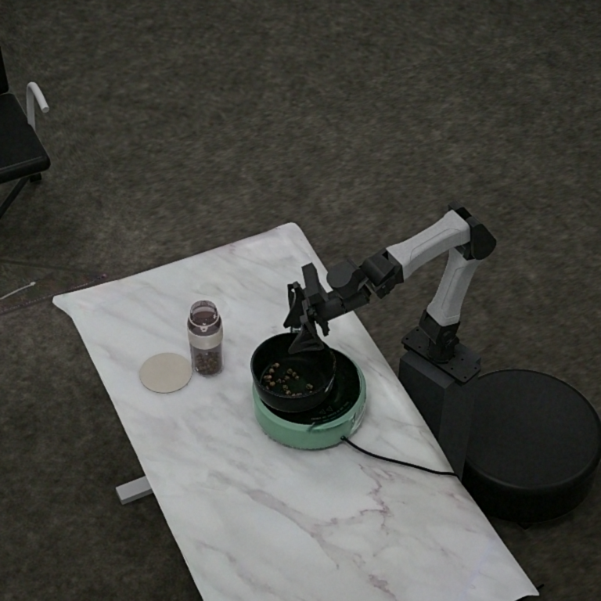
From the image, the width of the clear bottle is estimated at 0.08 m.
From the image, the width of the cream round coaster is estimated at 0.13 m.
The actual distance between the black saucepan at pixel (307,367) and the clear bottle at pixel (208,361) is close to 0.24 m.
